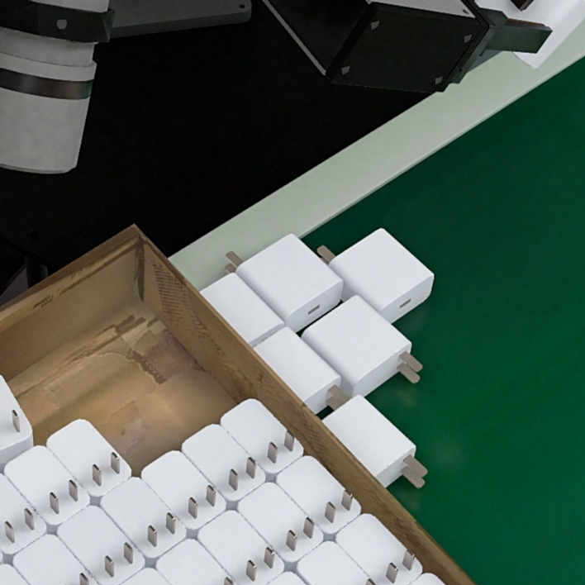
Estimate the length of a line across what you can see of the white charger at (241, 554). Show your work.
Actual span ≈ 2.8 cm
Endpoints: (223, 568), (262, 539)
Apparent span = √((262 - 223)² + (568 - 539)²) = 49 px
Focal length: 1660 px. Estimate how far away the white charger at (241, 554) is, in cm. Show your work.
Depth = focal length · actual span / apparent span = 1660 · 2.8 / 49 = 94.9 cm
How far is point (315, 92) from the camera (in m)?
1.725
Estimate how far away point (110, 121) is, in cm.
166.3
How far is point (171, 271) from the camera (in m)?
1.002
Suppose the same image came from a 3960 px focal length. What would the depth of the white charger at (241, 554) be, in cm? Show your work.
Depth = focal length · actual span / apparent span = 3960 · 2.8 / 49 = 226.3 cm
